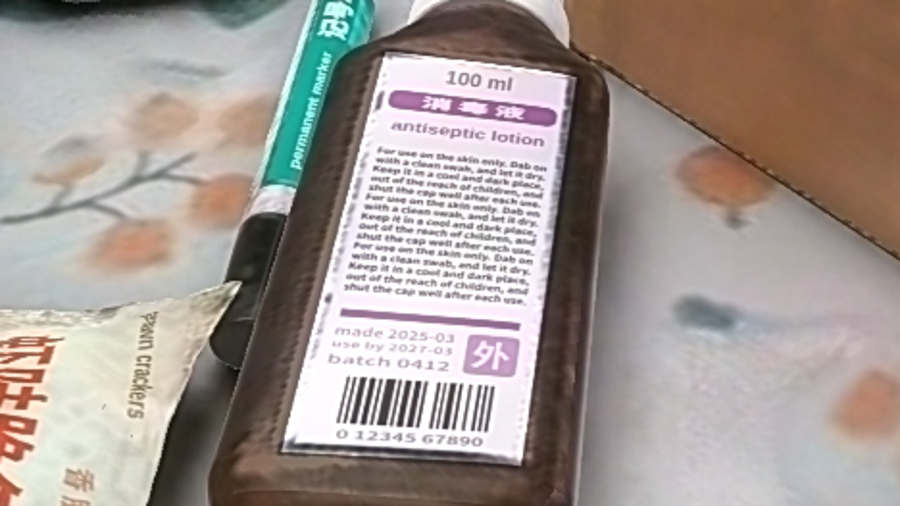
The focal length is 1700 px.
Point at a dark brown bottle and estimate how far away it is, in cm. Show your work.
Position in the image: (470, 195)
Edge pixels: (261, 301), (591, 330)
Size in pixels = sqrt((591 - 261)^2 + (330 - 301)^2) = 331 px
Real size: about 6.0 cm
Distance from the camera = focal length * real size / size in pixels = 1700 * 6.0 / 331 = 30.8 cm
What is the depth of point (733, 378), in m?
0.35
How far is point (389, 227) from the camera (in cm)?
32.1
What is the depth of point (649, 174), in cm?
40.1
